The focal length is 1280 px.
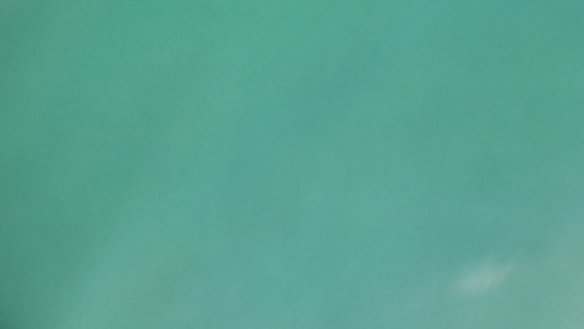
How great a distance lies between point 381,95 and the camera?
20.9 cm

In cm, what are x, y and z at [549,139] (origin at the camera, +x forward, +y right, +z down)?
(19.8, 4.0, -0.4)

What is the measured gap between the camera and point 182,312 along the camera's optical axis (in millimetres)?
223

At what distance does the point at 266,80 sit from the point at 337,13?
0.055 ft

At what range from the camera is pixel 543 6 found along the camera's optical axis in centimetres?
19.9

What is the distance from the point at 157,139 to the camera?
0.225 metres

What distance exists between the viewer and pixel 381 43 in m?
0.209

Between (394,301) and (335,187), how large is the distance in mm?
21

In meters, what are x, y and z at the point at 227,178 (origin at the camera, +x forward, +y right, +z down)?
(0.220, -0.011, 0.002)

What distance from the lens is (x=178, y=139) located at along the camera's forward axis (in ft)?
0.734

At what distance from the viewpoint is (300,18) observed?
21.5 centimetres

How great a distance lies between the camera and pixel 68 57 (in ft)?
0.763

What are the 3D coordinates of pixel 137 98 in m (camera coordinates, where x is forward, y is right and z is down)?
(0.227, -0.027, -0.012)

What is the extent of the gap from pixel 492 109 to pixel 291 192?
37 mm

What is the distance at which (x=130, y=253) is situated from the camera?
227mm
